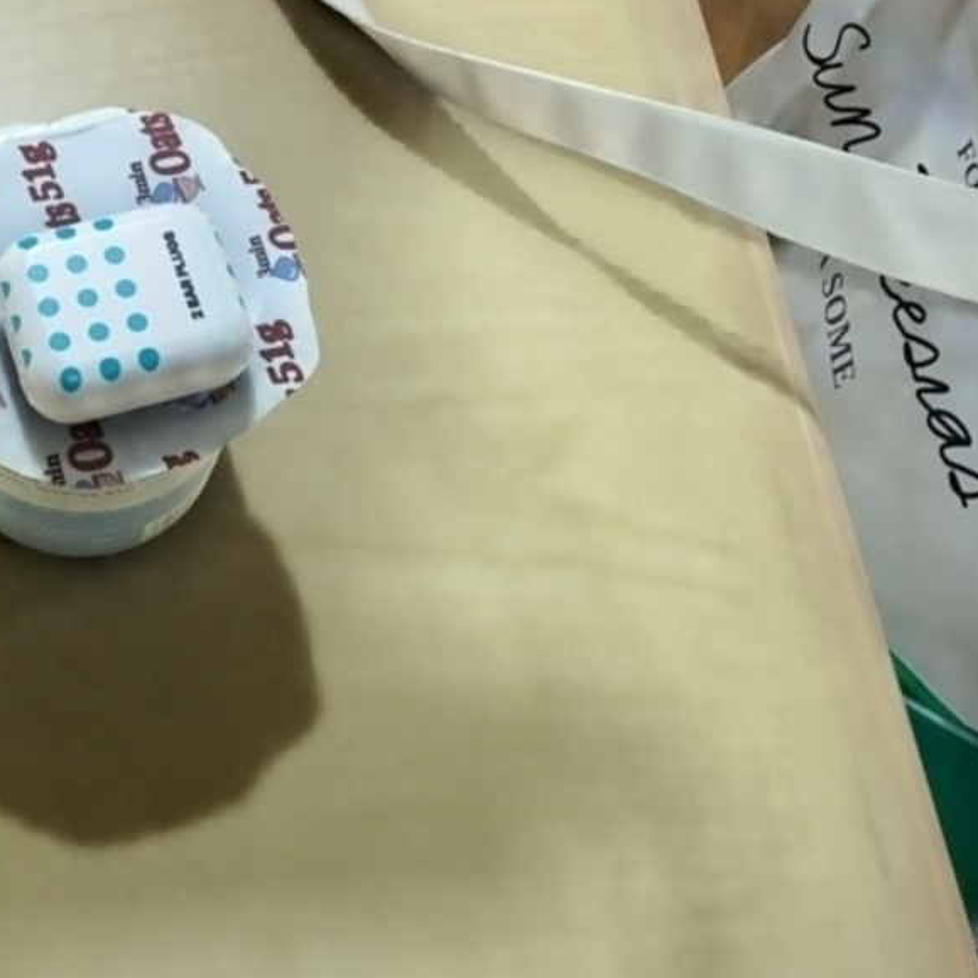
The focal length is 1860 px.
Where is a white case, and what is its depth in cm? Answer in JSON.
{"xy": [120, 347], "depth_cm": 39.4}
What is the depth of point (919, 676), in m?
0.583
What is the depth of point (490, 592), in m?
0.486
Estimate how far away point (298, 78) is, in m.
0.562
